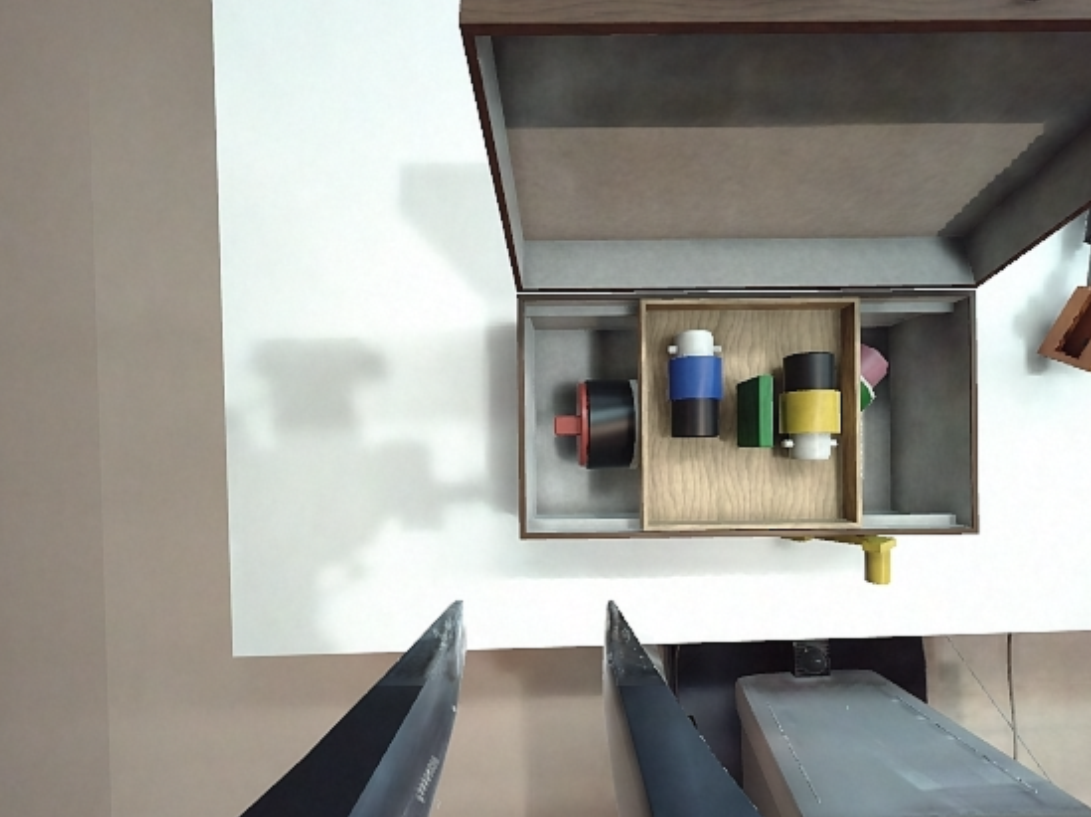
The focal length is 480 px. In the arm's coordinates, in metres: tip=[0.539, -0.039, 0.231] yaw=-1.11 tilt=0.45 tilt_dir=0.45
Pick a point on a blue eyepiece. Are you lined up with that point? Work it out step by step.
Blue eyepiece: at (690, 376)
Where the gripper would land: (563, 495)
Offset right in the image ≈ 0.074 m
Offset up in the image ≈ 0.076 m
Image right, in the arm's axes = (cos(yaw), sin(yaw)) = (cos(-1.11), sin(-1.11)) = (0.445, -0.896)
Image up, in the arm's axes = (-sin(yaw), cos(yaw)) = (0.896, 0.445)
Move = offset right × image right + offset up × image up = 0.074 × (0.445, -0.896) + 0.076 × (0.896, 0.445) = (0.101, -0.032) m
Target = tip + move = (0.539, -0.039) + (0.101, -0.032) = (0.640, -0.071) m
Length of the move = √(0.101² + (-0.032)²) = 0.106 m
Lined up (within 0.02 m)? 0.106 ≥ 0.02, so no
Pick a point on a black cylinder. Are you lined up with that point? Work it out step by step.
Black cylinder: at (571, 424)
Where the gripper would land: (563, 495)
Offset right in the image ≈ 0.007 m
Offset up in the image ≈ 0.051 m
Image right, in the arm's axes = (cos(yaw), sin(yaw)) = (cos(-1.11), sin(-1.11)) = (0.445, -0.896)
Image up, in the arm's axes = (-sin(yaw), cos(yaw)) = (0.896, 0.445)
Move = offset right × image right + offset up × image up = 0.007 × (0.445, -0.896) + 0.051 × (0.896, 0.445) = (0.049, 0.016) m
Target = tip + move = (0.539, -0.039) + (0.049, 0.016) = (0.588, -0.023) m
Length of the move = √(0.049² + 0.016²) = 0.052 m
Lined up (within 0.02 m)? 0.052 ≥ 0.02, so no
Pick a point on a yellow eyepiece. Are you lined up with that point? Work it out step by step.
Yellow eyepiece: at (807, 400)
Where the gripper would land: (563, 495)
Offset right in the image ≈ 0.140 m
Offset up in the image ≈ 0.063 m
Image right, in the arm's axes = (cos(yaw), sin(yaw)) = (cos(-1.11), sin(-1.11)) = (0.445, -0.896)
Image up, in the arm's axes = (-sin(yaw), cos(yaw)) = (0.896, 0.445)
Move = offset right × image right + offset up × image up = 0.140 × (0.445, -0.896) + 0.063 × (0.896, 0.445) = (0.119, -0.097) m
Target = tip + move = (0.539, -0.039) + (0.119, -0.097) = (0.658, -0.136) m
Length of the move = √(0.119² + (-0.097)²) = 0.154 m
Lined up (within 0.02 m)? 0.154 ≥ 0.02, so no
